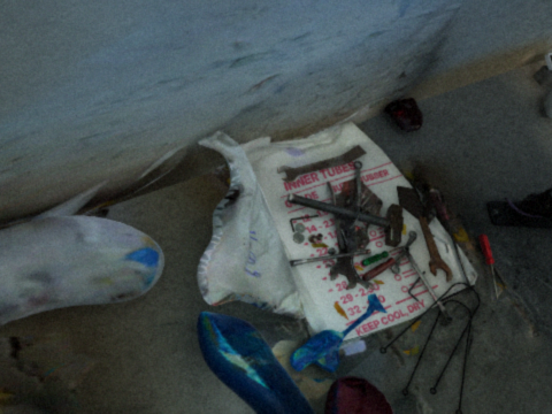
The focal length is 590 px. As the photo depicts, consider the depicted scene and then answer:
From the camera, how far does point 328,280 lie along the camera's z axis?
1438mm

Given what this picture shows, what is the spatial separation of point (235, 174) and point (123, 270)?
32.7 cm

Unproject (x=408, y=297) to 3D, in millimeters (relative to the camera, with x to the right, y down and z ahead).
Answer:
(324, 221, 1467)

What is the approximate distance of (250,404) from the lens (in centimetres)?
116.9

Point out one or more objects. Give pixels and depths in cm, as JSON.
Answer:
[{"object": "white sack", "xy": [311, 188], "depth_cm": 154.4}]

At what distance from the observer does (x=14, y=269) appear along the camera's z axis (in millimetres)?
1160

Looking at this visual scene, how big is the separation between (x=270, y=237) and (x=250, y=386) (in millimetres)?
339

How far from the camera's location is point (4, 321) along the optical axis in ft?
3.751

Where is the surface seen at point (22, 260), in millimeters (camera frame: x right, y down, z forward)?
(-512, 108, 1171)

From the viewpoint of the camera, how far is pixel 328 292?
142.2 cm

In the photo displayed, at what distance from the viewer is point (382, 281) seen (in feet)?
4.826

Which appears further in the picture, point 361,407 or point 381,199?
point 381,199

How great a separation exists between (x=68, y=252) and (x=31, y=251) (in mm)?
72

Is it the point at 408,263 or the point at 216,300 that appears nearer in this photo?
the point at 216,300

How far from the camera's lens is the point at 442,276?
151.7 cm

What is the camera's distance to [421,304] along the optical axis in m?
1.466

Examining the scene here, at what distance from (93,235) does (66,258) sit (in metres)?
0.077

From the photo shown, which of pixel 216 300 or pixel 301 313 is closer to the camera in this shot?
pixel 216 300
